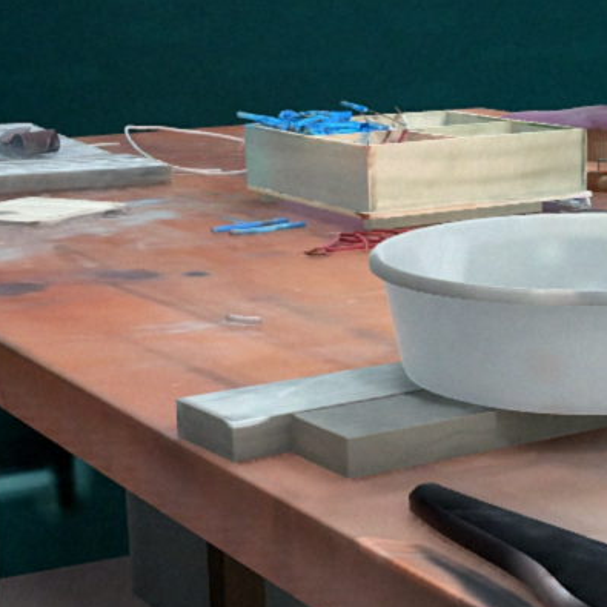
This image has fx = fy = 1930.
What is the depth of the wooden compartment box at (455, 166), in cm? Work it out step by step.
Real size ≈ 25.4 cm
Endpoints: (247, 181), (586, 157)
Apparent size = sqrt((586 - 247)^2 + (181 - 157)^2) = 340 px
Distance = focal length * real size / apparent size = 1930 * 25.4 / 340 = 144.2 cm
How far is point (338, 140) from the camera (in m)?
1.322
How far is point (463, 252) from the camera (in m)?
0.880
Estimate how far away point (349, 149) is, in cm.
130.5
